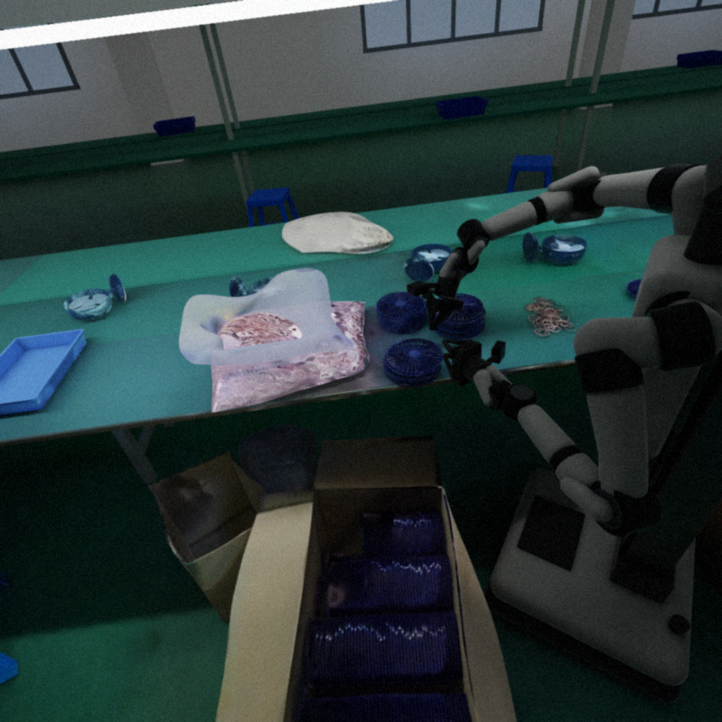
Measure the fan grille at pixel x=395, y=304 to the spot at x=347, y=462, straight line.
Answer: 1.7 ft
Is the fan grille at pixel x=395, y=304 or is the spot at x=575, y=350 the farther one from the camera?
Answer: the fan grille at pixel x=395, y=304
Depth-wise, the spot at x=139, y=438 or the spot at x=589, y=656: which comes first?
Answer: the spot at x=589, y=656
